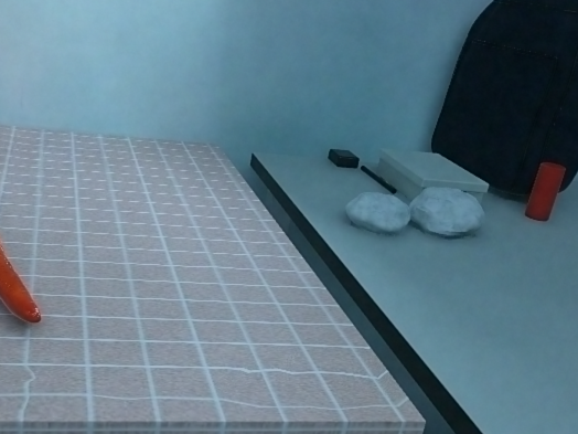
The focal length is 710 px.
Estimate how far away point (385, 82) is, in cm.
128.5
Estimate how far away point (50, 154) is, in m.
1.069
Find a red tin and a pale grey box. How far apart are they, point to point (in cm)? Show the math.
Red tin: at (547, 180), depth ≈ 107.5 cm
Pale grey box: at (442, 171), depth ≈ 111.6 cm
Gap in the image plane ≈ 14.6 cm
Depth gap = 111.6 - 107.5 = 4.1 cm
Straight-line distance = √(gap in the image plane² + depth gap²) = √(14.6² + 4.1²) = 15.2 cm
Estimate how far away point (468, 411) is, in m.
0.572
